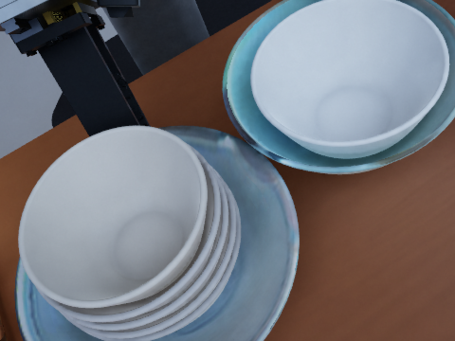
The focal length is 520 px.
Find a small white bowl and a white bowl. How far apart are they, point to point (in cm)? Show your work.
Small white bowl: pixel (109, 225), depth: about 29.6 cm
White bowl: pixel (350, 62), depth: about 36.5 cm
Gap in the image plane: about 18.5 cm
Depth gap = 36.5 - 29.6 = 6.9 cm
Distance = sqrt(gap in the image plane^2 + depth gap^2) = sqrt(18.5^2 + 6.9^2) = 19.7 cm
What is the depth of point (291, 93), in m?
0.356
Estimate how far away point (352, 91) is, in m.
0.365
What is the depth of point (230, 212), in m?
0.272
